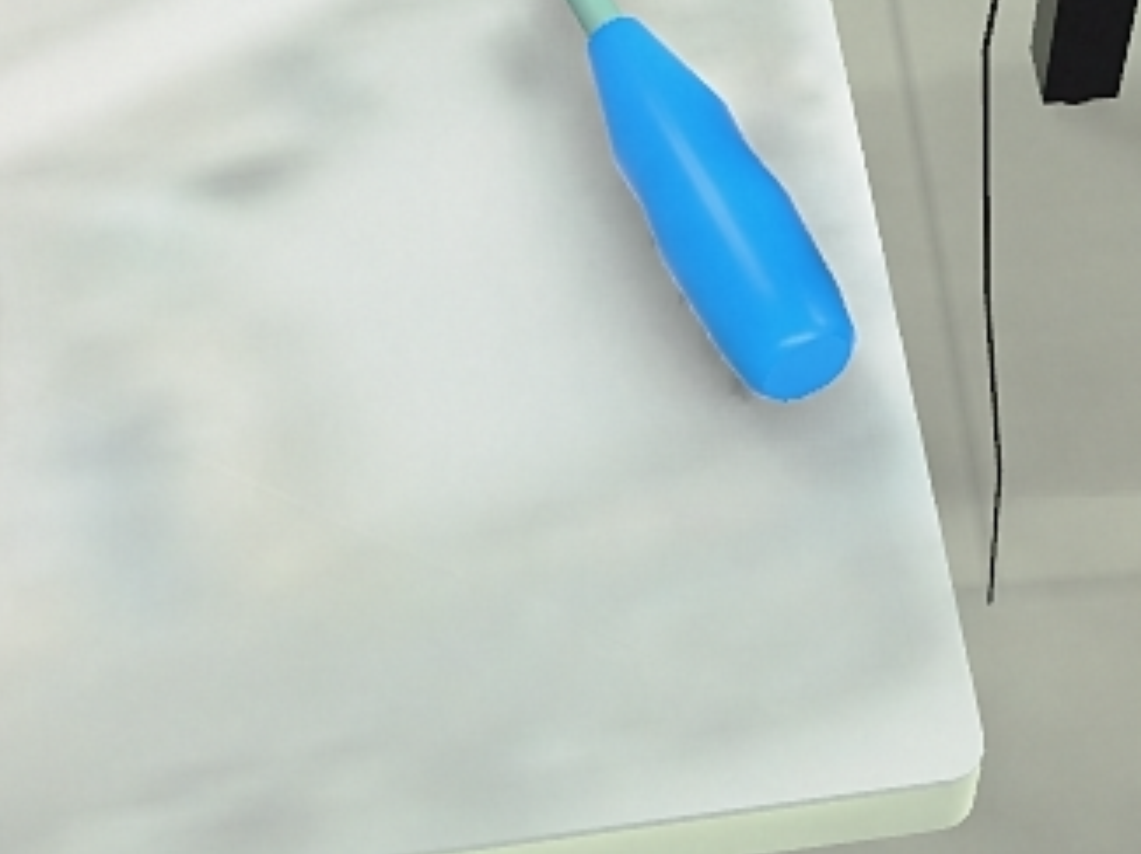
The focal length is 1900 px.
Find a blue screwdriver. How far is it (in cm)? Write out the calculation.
Pixel: (743, 243)
Opposite edges: (637, 200), (745, 138)
Apparent size = √((745 - 637)² + (200 - 138)²) = 125 px
Real size ≈ 2.2 cm
Depth = focal length × real size / apparent size = 1900 × 2.2 / 125 = 33.4 cm
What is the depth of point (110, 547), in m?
0.323
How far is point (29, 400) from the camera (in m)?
0.342
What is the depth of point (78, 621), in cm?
31.6
